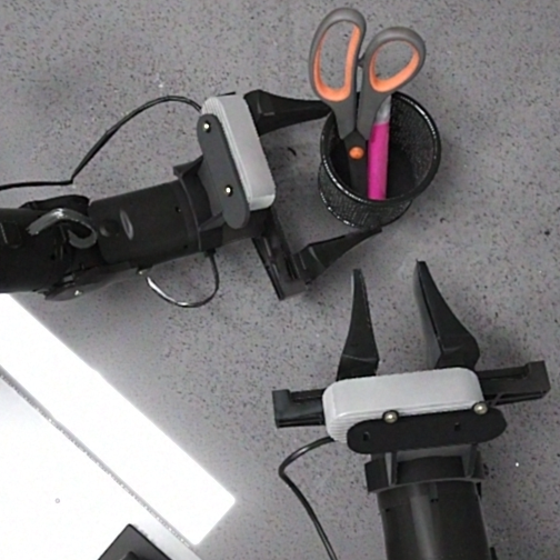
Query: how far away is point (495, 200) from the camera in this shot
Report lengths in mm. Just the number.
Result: 729
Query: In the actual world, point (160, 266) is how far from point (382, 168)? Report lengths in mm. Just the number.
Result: 201
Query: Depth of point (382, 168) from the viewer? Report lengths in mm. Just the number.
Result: 674
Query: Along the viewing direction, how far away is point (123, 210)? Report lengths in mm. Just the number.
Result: 599
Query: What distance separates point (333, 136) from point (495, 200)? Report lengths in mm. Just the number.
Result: 152
